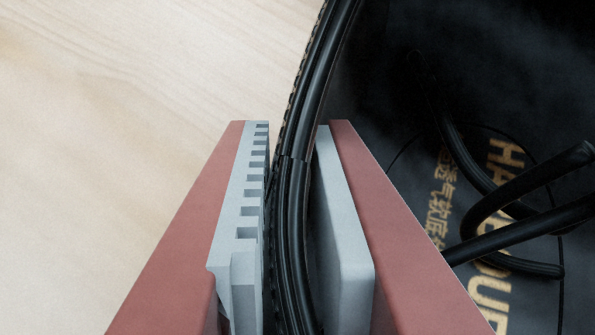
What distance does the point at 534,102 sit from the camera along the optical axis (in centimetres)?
10.5

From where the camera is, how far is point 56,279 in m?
0.157

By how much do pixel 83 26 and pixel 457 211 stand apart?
0.184 m

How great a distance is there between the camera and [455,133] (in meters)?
0.086

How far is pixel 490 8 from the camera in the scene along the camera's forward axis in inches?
4.63

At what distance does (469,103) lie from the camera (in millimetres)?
106

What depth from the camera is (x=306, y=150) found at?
0.175 ft

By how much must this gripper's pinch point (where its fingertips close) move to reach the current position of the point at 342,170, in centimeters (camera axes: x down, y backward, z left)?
(0.0, 2.2, -0.7)

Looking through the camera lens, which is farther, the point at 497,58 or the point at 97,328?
the point at 97,328

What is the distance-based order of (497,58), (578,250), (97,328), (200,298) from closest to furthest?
(200,298), (578,250), (497,58), (97,328)

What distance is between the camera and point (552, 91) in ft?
0.350

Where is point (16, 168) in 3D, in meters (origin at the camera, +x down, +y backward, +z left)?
(0.001, -0.171, 0.120)

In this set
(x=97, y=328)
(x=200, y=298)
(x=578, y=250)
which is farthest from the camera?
(x=97, y=328)

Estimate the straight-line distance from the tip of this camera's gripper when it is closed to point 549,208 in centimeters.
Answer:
6.5

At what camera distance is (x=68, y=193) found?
0.547 ft

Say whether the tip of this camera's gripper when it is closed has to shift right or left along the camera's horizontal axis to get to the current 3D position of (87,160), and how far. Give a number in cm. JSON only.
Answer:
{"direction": "left", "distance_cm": 8.8}

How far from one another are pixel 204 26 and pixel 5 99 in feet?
0.312

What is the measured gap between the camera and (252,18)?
7.33 inches

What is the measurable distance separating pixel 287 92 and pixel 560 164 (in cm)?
12.6

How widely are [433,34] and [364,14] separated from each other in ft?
0.098

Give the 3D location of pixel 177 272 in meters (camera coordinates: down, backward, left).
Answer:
(0.009, -0.033, 0.010)

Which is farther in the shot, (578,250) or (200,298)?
(578,250)

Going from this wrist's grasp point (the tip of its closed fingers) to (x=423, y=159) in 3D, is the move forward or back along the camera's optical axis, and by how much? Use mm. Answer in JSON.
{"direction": "forward", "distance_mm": 25}

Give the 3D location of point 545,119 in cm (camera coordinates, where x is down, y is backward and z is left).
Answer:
(-1.3, -10.4, -6.4)

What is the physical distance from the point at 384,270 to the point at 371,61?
0.266 feet

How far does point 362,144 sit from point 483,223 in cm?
5.1

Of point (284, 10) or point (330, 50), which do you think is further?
point (284, 10)
